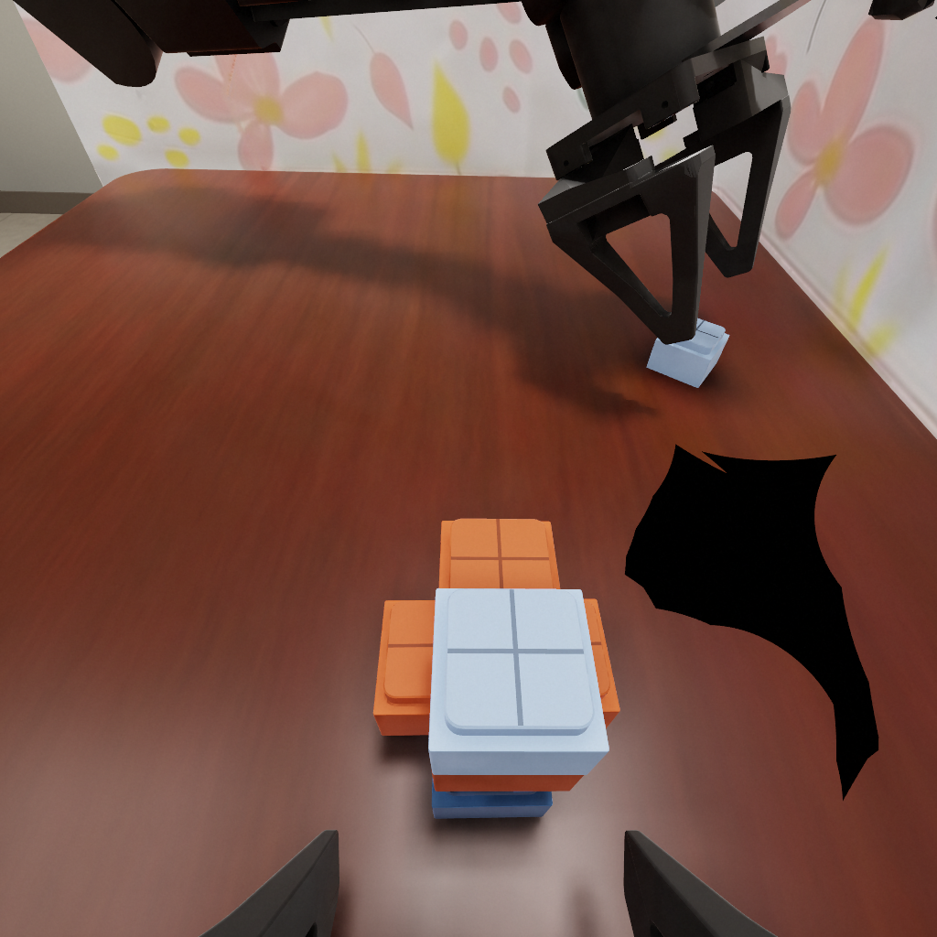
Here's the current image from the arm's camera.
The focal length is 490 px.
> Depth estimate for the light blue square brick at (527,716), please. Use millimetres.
85 millimetres
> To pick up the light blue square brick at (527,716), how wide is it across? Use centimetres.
3.2 centimetres
